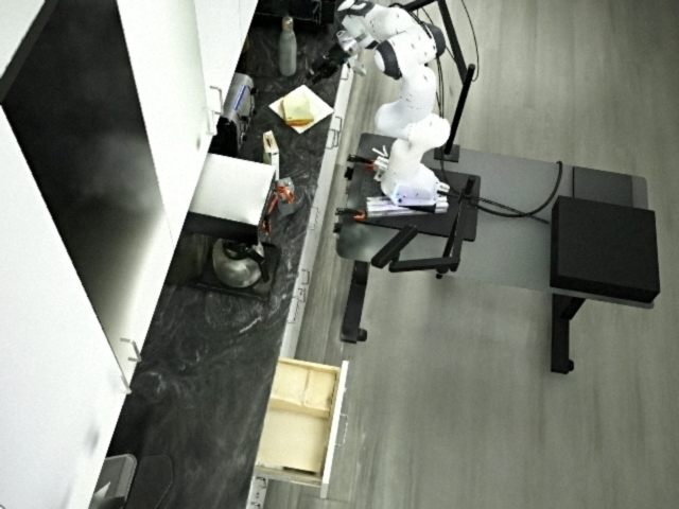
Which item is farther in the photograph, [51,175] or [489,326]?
[489,326]

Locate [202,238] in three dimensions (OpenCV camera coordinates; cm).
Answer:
(-43.4, -5.2, 235.7)

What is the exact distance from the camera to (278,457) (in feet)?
7.665

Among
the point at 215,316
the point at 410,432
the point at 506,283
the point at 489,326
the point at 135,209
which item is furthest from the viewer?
the point at 489,326

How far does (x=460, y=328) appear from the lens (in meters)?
3.415

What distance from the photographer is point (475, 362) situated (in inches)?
130.98

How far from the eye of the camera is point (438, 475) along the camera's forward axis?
9.975ft

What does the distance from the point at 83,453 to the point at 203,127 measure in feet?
3.128

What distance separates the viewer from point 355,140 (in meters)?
3.993

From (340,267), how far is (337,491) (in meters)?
1.052

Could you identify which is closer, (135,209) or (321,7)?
(135,209)

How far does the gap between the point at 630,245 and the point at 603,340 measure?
2.838ft

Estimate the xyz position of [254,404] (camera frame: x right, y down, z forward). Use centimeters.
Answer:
(-25.8, 45.3, 225.2)

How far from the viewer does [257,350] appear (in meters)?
2.349

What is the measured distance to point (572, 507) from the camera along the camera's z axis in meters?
3.003

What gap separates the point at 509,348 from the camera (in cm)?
337.4

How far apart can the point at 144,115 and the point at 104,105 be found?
0.232 metres
